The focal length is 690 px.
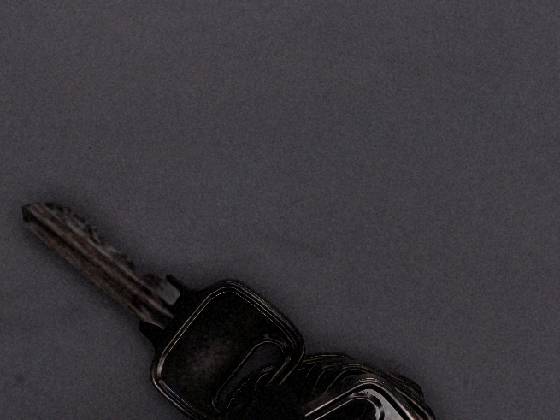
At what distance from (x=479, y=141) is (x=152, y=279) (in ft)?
0.200

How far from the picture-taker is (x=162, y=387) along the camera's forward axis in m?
0.117

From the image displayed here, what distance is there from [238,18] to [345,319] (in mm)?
56

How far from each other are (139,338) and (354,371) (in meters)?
0.037

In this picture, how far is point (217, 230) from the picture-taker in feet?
0.395

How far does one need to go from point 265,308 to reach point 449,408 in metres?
0.037

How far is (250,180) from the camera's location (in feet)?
0.396

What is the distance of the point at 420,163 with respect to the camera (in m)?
0.121

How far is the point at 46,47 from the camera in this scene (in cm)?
12.1

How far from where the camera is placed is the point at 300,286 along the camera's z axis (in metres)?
0.120

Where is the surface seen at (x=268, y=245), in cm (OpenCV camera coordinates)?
(-0.2, 0.6, 12.0)

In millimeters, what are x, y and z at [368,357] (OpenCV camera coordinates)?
(15, 25, 120)

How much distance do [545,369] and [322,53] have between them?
0.219 feet

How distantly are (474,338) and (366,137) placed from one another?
0.129 feet

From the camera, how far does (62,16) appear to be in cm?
12.2

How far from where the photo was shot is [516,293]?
0.395ft

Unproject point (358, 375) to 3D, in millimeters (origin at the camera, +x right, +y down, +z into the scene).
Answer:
(13, 27, 111)

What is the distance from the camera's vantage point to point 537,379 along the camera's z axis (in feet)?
0.393
